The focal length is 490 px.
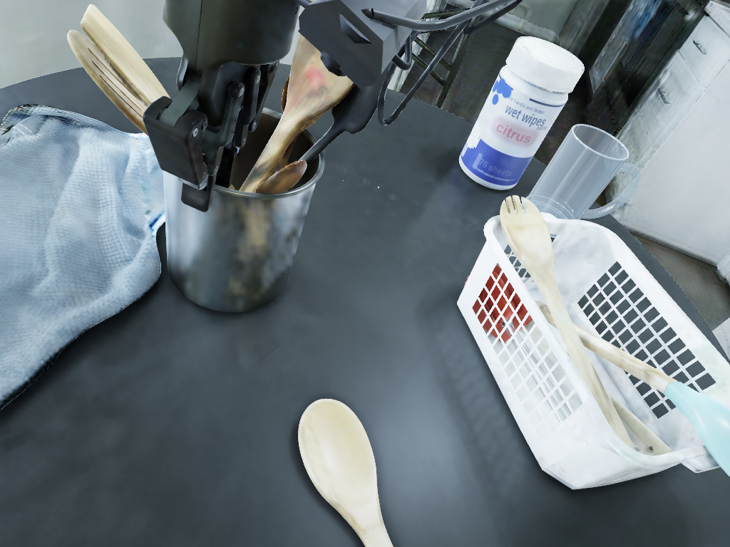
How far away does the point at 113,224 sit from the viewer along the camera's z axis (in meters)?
0.513

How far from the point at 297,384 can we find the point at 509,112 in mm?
513

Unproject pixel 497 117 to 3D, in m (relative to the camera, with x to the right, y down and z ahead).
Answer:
(0.201, -0.235, 0.746)

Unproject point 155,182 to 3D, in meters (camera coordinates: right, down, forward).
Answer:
(-0.250, -0.109, 0.591)

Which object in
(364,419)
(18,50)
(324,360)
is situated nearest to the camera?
(364,419)

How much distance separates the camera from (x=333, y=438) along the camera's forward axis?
0.436 m

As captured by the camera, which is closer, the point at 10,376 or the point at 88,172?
the point at 10,376

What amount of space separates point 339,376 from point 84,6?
1121mm

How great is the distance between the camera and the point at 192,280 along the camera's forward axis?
18.74 inches

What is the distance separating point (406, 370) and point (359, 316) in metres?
0.079

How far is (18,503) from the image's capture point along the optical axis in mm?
345

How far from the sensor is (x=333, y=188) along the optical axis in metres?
0.698

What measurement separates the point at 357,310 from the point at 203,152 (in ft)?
0.901

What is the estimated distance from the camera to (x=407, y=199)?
2.392ft

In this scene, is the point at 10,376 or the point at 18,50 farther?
the point at 18,50

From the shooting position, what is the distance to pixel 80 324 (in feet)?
1.406

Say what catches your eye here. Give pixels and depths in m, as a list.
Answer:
- wooden spoon (333, 429): 0.440 m
- blue spoon (716, 417): 0.405 m
- white basket (582, 440): 0.423 m
- white lidded canister (503, 134): 0.751 m
- wooden utensil (529, 251): 0.548 m
- clear mug (564, 193): 0.717 m

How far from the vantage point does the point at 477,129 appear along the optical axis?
78.9 centimetres
